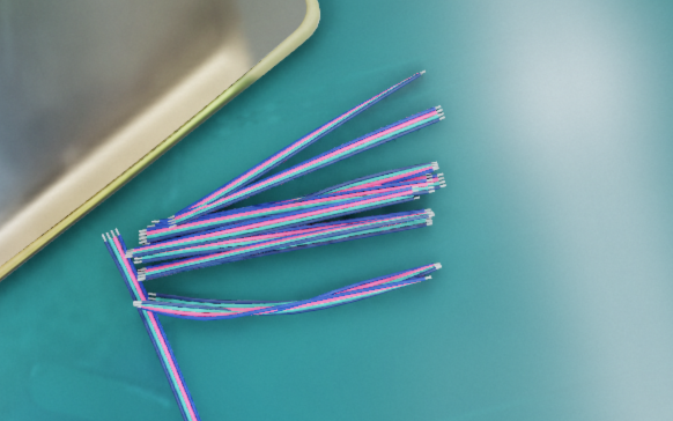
pixel (x=245, y=242) camera depth - 40.7 cm
pixel (x=24, y=197) camera distance - 41.2 cm
pixel (x=126, y=182) distance from lens - 41.6 cm
pixel (x=167, y=1) depth value - 42.0 cm
pixel (x=126, y=182) / pixel (x=17, y=80) distance - 5.1 cm
depth reading for pixel (x=60, y=78) - 41.7 cm
pixel (x=248, y=224) z-depth - 40.8 cm
